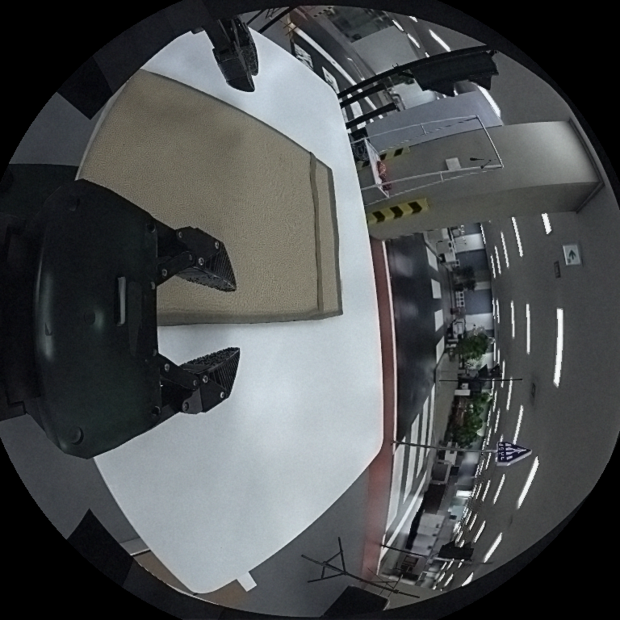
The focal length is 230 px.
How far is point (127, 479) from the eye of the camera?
130 millimetres

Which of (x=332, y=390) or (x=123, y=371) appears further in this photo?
(x=332, y=390)

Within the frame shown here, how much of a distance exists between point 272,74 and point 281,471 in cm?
77.6

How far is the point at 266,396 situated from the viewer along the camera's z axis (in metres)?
0.28

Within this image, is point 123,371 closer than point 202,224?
Yes

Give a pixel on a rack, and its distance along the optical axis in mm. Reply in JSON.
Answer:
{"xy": [376, 179], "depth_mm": 1684}

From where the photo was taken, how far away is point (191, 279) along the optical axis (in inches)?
5.96

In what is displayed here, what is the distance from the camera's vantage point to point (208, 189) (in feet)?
0.74

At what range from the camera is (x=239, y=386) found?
0.831ft

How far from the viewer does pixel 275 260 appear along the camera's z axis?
0.994ft

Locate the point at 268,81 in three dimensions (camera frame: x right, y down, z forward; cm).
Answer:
(-8.8, -48.5, 31.4)

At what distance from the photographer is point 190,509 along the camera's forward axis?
0.17 metres

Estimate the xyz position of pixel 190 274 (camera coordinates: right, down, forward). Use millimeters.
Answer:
(-80, -23, 138)

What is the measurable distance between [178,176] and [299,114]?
0.37 m

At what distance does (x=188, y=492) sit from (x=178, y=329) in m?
0.19

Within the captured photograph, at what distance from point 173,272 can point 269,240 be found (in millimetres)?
209

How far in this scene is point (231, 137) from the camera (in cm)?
24.7

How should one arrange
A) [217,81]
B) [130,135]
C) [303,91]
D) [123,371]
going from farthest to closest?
[303,91] → [217,81] → [130,135] → [123,371]
